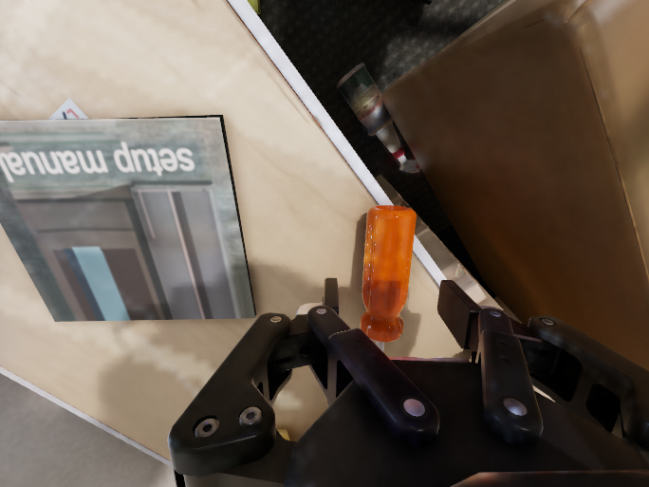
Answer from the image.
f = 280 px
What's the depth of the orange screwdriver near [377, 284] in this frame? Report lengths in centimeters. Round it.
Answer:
17 cm
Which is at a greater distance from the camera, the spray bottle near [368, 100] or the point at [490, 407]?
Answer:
The spray bottle near [368, 100]
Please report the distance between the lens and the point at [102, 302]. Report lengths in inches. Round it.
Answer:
8 in
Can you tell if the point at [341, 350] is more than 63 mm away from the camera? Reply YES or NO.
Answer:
YES
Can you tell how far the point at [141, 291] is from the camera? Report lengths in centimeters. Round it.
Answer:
21 cm
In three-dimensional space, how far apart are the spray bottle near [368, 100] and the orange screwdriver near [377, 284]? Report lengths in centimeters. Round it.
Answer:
67 cm
